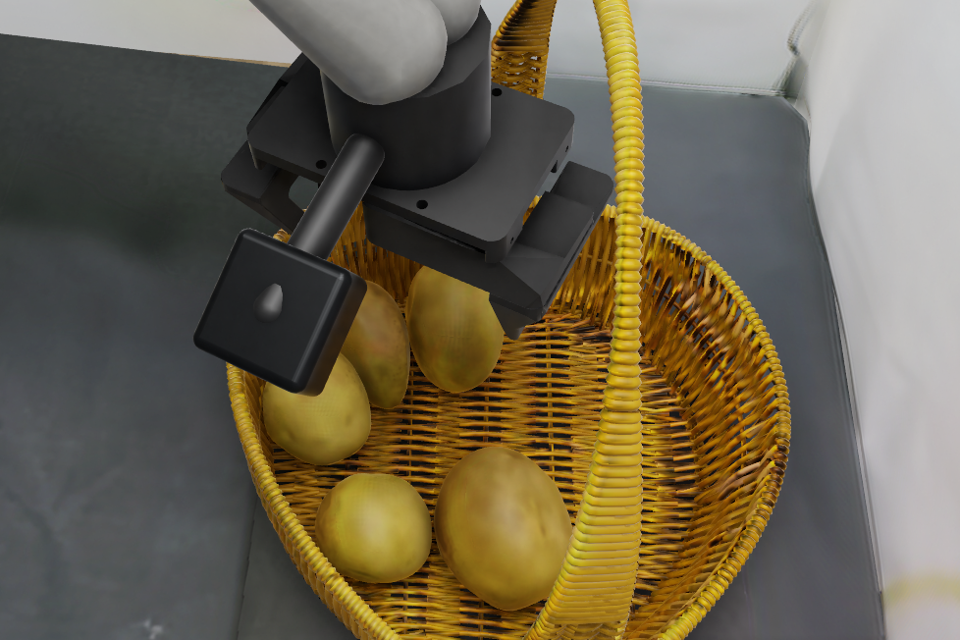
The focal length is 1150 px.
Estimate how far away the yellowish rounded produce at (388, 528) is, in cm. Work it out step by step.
Physical size ≈ 5.2 cm
Edges: (315, 528), (431, 528)
Size in the image = 431 − 315 = 116 px
Distance = focal length × physical size / size in the image = 1150 × 5.2 / 116 = 51.6 cm
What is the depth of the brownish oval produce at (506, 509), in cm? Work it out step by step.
Physical size ≈ 6.5 cm
Edges: (476, 595), (526, 456)
Size in the image = √((526 − 476)² + (595 − 456)²) = 148 px
Distance = focal length × physical size / size in the image = 1150 × 6.5 / 148 = 50.5 cm
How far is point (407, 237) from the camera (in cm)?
40.1
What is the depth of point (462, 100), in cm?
36.4
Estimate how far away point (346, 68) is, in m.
0.34
